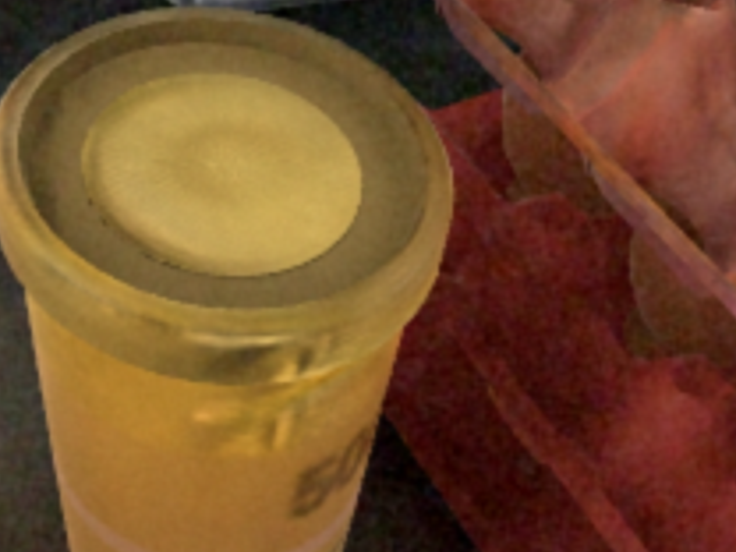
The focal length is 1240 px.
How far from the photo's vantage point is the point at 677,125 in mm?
218

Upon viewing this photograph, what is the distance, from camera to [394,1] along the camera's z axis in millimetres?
443

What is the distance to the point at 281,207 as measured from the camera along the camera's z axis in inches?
7.63

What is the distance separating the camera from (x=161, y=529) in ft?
0.718

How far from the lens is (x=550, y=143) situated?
0.267m

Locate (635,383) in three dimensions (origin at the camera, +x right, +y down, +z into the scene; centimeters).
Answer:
(5.1, 2.1, 24.5)

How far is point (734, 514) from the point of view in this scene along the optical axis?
23.9 cm

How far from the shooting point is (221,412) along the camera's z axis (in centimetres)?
18.9

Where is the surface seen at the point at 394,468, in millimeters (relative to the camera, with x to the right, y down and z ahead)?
(6, 50, 321)

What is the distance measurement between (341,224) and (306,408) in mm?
30

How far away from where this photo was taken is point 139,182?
19.2cm

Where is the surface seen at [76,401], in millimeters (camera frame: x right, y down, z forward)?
(-49, 21, 202)

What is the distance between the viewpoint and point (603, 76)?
0.218 m
